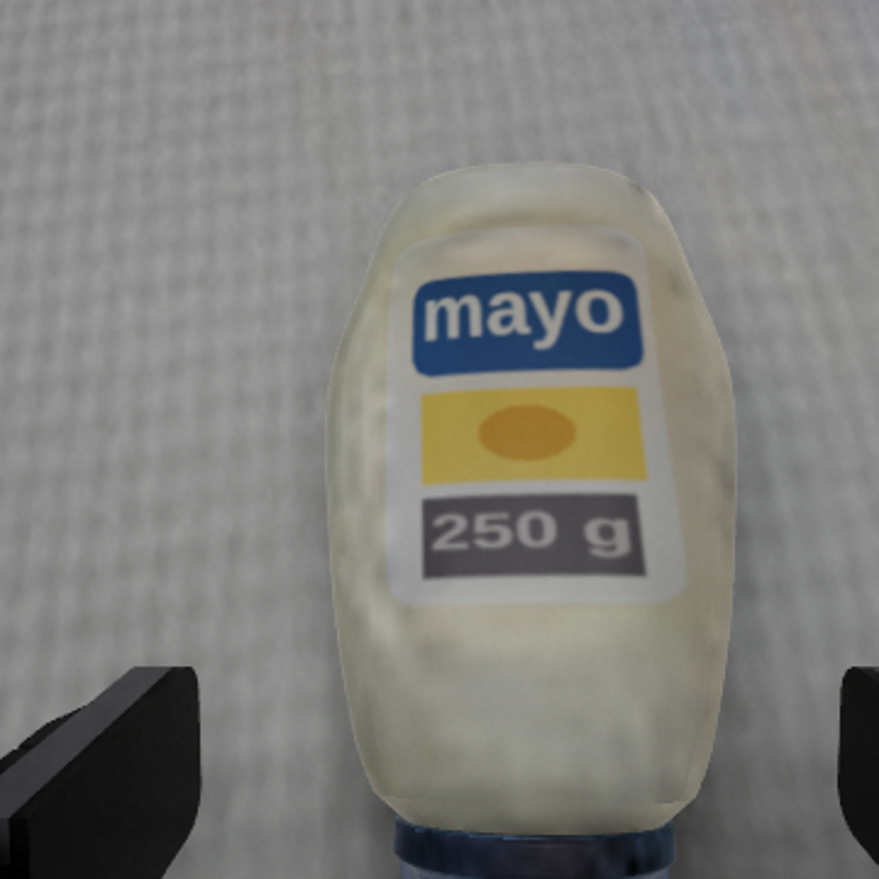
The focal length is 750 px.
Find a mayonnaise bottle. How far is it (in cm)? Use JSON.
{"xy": [592, 394], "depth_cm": 12.5}
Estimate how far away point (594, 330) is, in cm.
12.9
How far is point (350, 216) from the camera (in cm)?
19.1
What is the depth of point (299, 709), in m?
0.151
